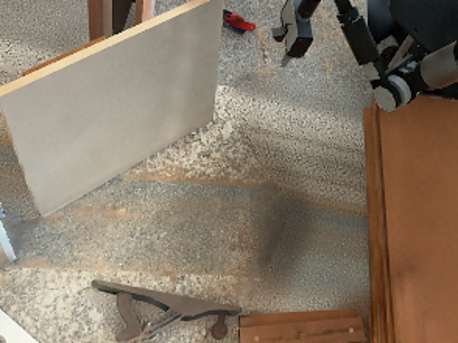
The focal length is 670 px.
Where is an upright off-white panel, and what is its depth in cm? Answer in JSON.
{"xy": [133, 94], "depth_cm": 150.1}
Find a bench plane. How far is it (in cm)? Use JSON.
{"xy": [169, 303], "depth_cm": 153.5}
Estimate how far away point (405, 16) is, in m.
1.813
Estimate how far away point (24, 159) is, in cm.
140.3
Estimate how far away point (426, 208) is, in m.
1.768
